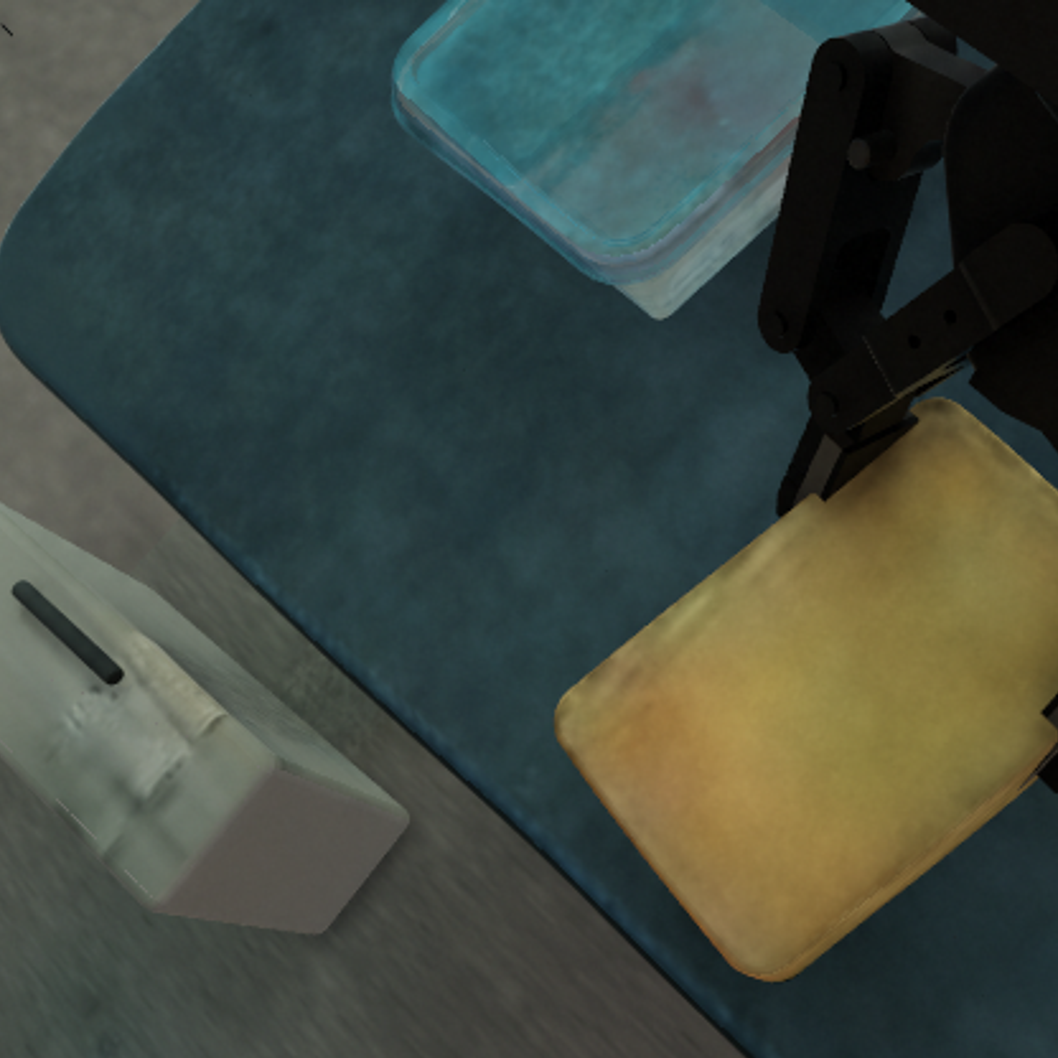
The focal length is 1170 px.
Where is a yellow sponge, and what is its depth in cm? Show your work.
Position in the image: (850, 756)
Edge pixels: (748, 544), (979, 826)
Span in the image = √((979 - 748)² + (826 - 544)²) = 365 px
True span ≈ 7.1 cm
Distance = focal length · true span / span in the image = 1170 · 7.1 / 365 = 22.8 cm
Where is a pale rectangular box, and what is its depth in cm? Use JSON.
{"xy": [90, 718], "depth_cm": 89.6}
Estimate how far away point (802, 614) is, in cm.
23.5
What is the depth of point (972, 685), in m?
0.222
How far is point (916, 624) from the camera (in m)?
0.229
